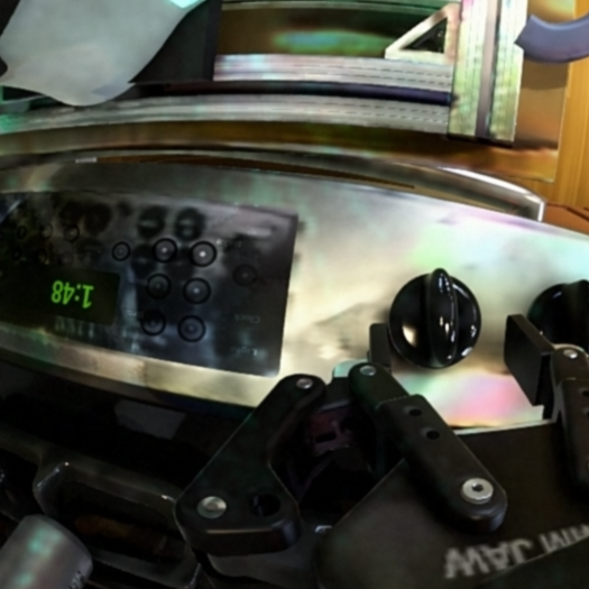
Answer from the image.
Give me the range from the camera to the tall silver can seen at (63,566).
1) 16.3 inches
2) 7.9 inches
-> 2
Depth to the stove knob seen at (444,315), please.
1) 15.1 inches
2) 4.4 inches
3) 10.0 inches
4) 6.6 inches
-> 4
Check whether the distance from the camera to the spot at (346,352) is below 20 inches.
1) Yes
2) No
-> 1
